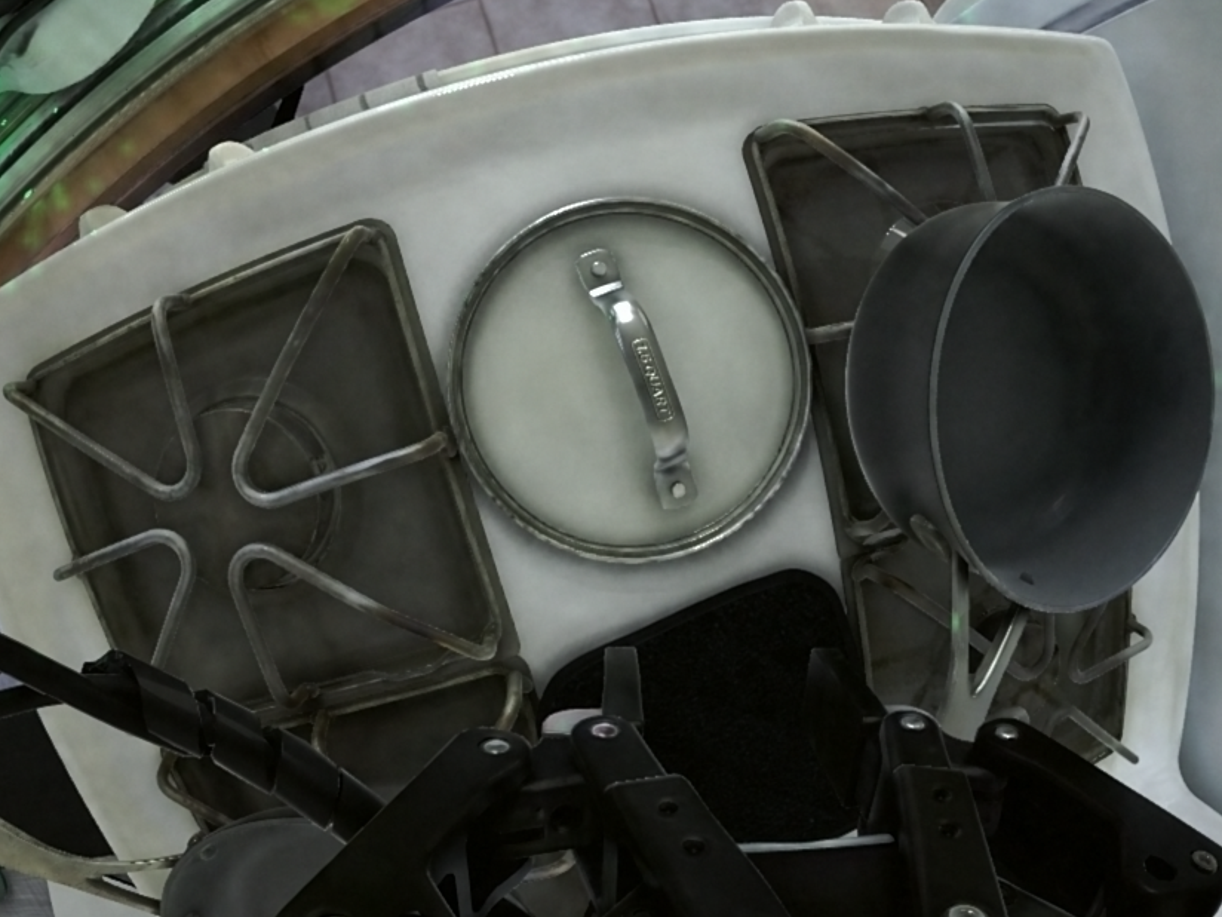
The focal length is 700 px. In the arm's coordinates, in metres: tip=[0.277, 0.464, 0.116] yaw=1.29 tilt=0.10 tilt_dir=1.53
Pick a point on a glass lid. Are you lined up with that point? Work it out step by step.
Glass lid: at (665, 389)
Spot straight below the gripper: (624, 538)
Gap right in the picture ≈ 0.009 m
Gap up in the picture ≈ 0.068 m
Picture right, in the arm's axes = (cos(yaw), sin(yaw)) = (cos(1.29), sin(1.29)) = (0.277, 0.961)
Picture up, in the arm's axes = (-sin(yaw), cos(yaw)) = (-0.961, 0.277)
Move = gap right × picture right + gap up × picture up = 0.009 × (0.277, 0.961) + 0.068 × (-0.961, 0.277) = (-0.063, 0.027) m
Goal = tip + move = (0.277, 0.464) + (-0.063, 0.027) = (0.214, 0.491) m
Length of the move = √((-0.063)² + 0.027²) = 0.069 m
Lined up (within 0.02 m)? 0.069 ≥ 0.02, so no
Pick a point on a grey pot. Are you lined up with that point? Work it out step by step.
Grey pot: at (1069, 370)
Spot straight below the gripper: (624, 538)
Gap right in the picture ≈ 0.228 m
Gap up in the picture ≈ 0.093 m
Picture right, in the arm's axes = (cos(yaw), sin(yaw)) = (cos(1.29), sin(1.29)) = (0.277, 0.961)
Picture up, in the arm's axes = (-sin(yaw), cos(yaw)) = (-0.961, 0.277)
Move = gap right × picture right + gap up × picture up = 0.228 × (0.277, 0.961) + 0.093 × (-0.961, 0.277) = (-0.026, 0.245) m
Goal = tip + move = (0.277, 0.464) + (-0.026, 0.245) = (0.251, 0.709) m
Length of the move = √((-0.026)² + 0.245²) = 0.246 m
Lined up (within 0.02 m)? 0.246 ≥ 0.02, so no
